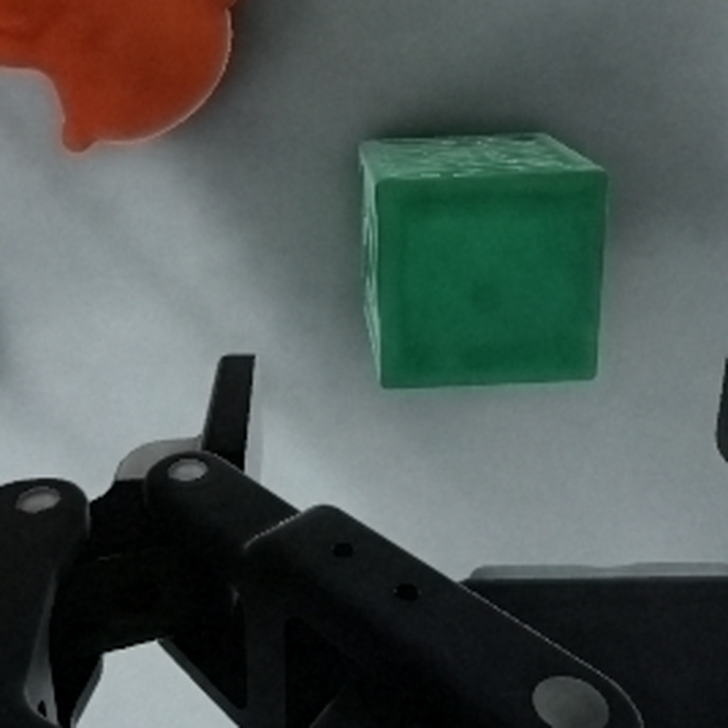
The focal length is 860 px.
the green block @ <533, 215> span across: 65 mm
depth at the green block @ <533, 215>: 202 mm
